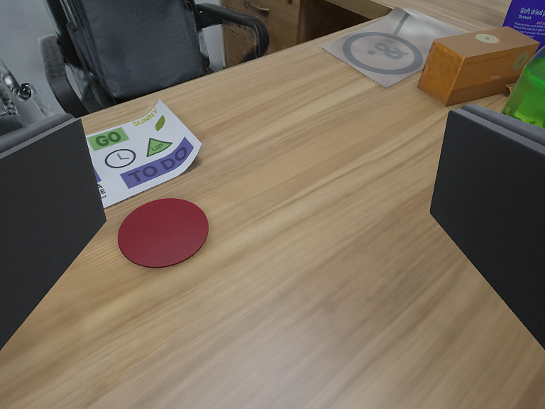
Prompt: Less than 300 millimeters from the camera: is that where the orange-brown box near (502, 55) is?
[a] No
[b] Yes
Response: [a] No

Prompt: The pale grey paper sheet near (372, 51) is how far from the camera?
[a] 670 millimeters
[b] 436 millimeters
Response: [a] 670 millimeters

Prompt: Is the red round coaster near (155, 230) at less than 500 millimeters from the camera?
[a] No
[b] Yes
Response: [b] Yes

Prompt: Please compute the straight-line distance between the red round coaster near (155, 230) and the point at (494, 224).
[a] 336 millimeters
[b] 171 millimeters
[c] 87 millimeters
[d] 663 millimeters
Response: [a] 336 millimeters

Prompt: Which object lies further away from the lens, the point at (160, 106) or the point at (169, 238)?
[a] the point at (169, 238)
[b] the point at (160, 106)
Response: [b] the point at (160, 106)

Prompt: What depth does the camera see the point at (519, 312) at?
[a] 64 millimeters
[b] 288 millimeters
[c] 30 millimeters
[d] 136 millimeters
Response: [a] 64 millimeters

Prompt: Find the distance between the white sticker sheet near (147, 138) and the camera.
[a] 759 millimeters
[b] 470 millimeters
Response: [b] 470 millimeters

